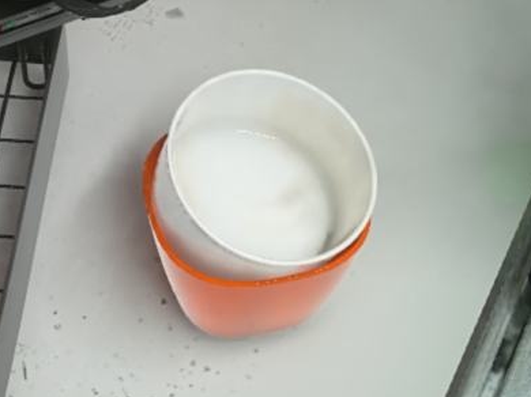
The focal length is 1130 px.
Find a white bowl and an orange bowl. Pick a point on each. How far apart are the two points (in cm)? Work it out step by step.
White bowl: pixel (278, 176), depth ≈ 60.3 cm
Orange bowl: pixel (300, 295), depth ≈ 56.5 cm
Offset in the image plane ≈ 6.2 cm
Depth offset = 60.3 - 56.5 = 3.8 cm
Straight-line distance = sqrt(offset in the image plane^2 + depth offset^2) = sqrt(6.2^2 + 3.8^2) = 7.3 cm
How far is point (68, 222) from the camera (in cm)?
66.3
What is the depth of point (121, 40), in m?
0.749
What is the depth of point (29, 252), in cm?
60.1
